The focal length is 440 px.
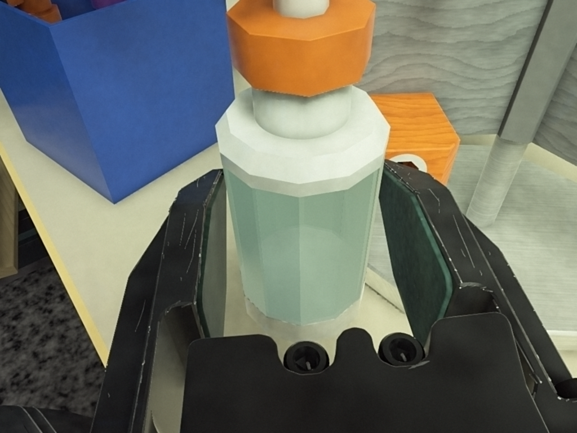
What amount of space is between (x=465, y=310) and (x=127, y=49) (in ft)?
0.800

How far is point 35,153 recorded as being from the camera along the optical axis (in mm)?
343

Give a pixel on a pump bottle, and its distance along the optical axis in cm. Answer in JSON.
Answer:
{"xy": [292, 142], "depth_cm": 9.3}

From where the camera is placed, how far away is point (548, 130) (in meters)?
0.205

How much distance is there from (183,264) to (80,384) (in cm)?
110.2

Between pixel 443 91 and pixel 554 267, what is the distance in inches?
4.59

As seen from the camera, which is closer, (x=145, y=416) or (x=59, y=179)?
(x=145, y=416)

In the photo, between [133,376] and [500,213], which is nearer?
[133,376]

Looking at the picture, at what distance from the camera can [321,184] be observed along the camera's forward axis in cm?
9.1

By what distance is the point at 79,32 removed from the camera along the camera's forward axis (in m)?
0.230

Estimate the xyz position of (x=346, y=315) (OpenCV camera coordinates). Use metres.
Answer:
(0.018, 0.030, 0.135)

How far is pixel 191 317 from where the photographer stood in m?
0.076

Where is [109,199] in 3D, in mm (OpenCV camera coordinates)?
(-121, -12, 299)

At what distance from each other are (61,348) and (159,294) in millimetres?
1173

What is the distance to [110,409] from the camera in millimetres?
67

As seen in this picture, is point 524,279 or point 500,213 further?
point 500,213

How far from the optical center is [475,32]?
18.3 centimetres

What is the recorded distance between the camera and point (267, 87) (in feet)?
0.275
